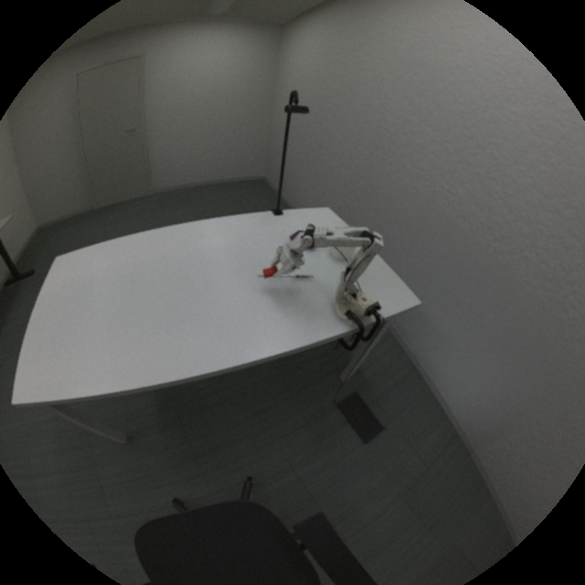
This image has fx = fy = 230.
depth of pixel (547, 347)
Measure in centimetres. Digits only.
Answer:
54.5
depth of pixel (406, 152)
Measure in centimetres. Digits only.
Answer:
107.0
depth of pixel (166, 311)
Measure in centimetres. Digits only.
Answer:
59.0
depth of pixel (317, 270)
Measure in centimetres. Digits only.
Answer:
79.0
